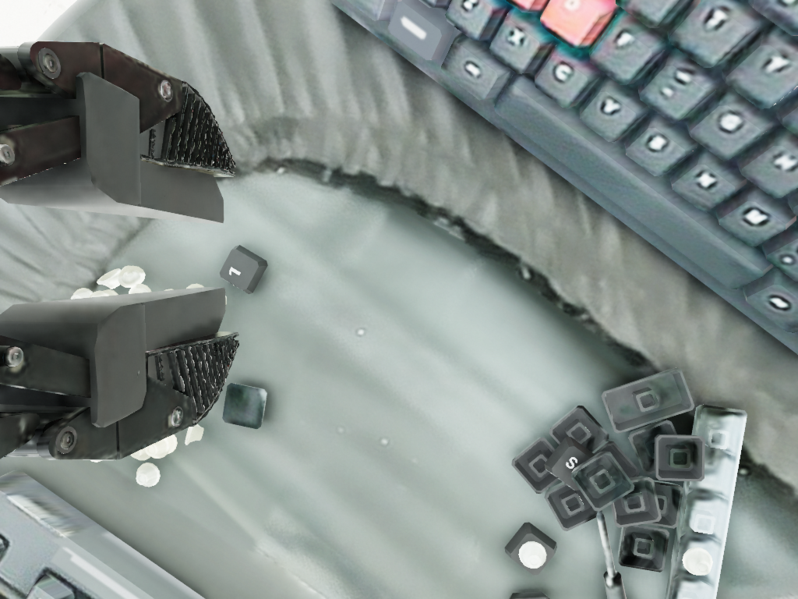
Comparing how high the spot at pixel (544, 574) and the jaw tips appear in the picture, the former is lower.
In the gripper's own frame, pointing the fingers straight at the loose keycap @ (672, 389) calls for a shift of 176 millimetres to the right and 53 millimetres down.
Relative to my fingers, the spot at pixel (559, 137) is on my right.
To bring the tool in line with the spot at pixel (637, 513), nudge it right.
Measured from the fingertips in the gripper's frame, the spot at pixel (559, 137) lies 127 millimetres to the right, 42 millimetres up and 7 millimetres forward.
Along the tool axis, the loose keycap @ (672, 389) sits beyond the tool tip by 26 millimetres.
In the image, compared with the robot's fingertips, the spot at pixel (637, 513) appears lower.
